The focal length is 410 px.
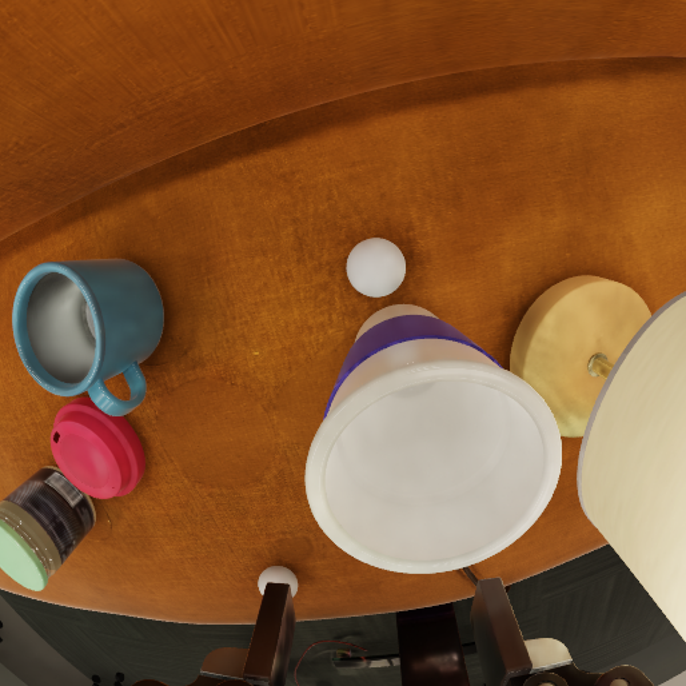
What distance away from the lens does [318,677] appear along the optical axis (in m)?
1.230

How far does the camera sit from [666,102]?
21.9 centimetres

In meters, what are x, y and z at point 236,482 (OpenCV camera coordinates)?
(-0.089, 0.118, 0.321)

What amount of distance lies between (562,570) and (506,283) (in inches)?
45.92

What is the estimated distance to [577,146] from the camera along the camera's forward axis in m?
0.237

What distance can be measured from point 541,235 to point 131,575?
0.533 metres

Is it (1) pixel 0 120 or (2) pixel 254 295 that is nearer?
(1) pixel 0 120

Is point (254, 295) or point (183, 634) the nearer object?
point (254, 295)

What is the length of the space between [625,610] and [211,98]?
1936mm

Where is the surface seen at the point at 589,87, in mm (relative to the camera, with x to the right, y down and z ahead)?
(184, -189, 220)

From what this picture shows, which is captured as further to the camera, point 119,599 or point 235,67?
point 119,599

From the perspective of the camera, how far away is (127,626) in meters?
1.198

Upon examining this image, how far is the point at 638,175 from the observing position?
0.780ft

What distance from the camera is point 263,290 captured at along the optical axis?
0.275 m

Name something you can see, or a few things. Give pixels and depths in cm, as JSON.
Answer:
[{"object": "white cup", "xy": [462, 489], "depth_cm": 17.4}, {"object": "white ball", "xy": [378, 256], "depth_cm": 23.2}, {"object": "pinkish-red lid", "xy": [106, 451], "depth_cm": 28.2}, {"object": "blue cup", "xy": [67, 345], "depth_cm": 25.0}, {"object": "container", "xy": [46, 511], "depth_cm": 28.0}]

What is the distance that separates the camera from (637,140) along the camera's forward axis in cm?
23.2

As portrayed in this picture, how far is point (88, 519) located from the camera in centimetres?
32.7

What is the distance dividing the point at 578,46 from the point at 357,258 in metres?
0.197
